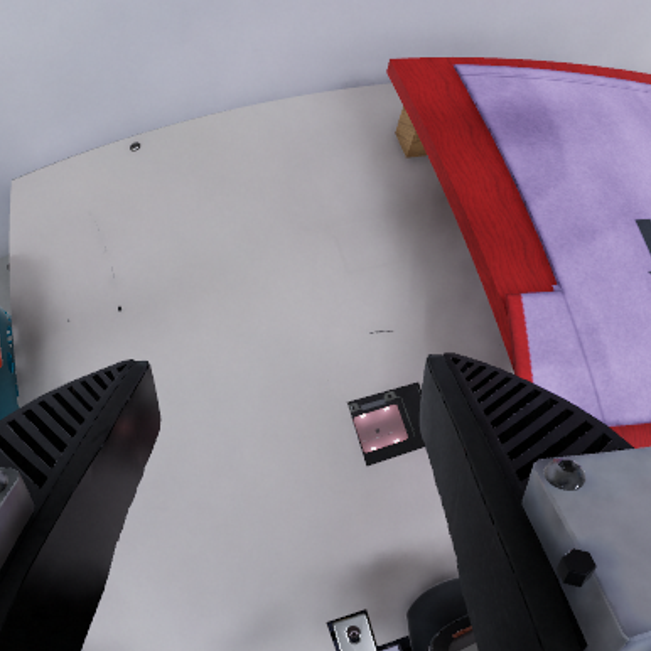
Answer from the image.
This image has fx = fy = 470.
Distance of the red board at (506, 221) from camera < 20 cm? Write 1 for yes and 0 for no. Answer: 0
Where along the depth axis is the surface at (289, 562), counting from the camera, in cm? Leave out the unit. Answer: 36.8
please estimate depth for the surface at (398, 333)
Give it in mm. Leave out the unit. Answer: 443
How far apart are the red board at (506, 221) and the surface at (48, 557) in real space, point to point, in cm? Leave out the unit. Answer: 39.0
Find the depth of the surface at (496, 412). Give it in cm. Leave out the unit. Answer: 9.5
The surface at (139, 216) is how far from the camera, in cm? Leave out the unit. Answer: 46.7
